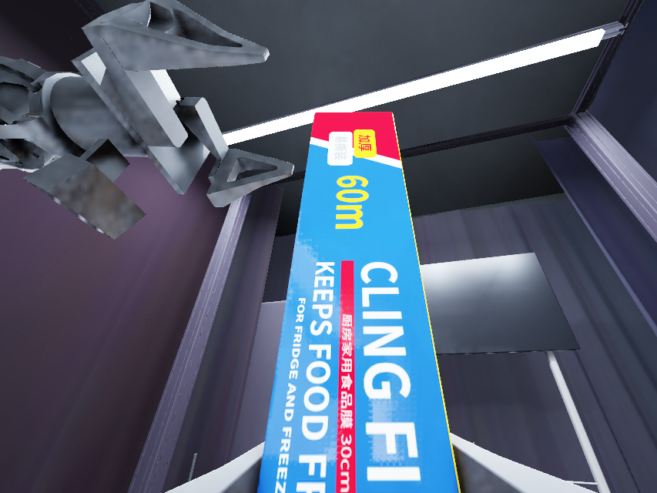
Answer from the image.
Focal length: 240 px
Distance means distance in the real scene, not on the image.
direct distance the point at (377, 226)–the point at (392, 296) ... 0.032 m.
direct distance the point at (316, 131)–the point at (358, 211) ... 0.066 m.
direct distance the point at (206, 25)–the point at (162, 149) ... 0.095 m.
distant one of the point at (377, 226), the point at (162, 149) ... The point at (162, 149).
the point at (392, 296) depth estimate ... 0.083 m.
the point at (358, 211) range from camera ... 0.106 m.
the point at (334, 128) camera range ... 0.143 m.
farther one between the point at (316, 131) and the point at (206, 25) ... The point at (206, 25).
